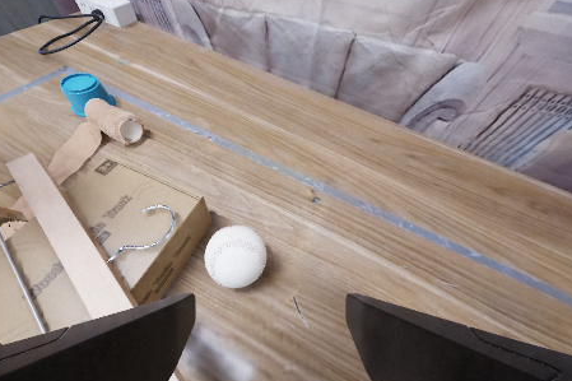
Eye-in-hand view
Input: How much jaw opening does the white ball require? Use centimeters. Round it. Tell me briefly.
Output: 7cm, roughly.
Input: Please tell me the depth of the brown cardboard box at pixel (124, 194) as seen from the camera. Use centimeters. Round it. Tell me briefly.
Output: 24cm or so.
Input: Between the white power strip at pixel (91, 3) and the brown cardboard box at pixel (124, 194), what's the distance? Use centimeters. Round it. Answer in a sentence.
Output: It comes to 68cm.
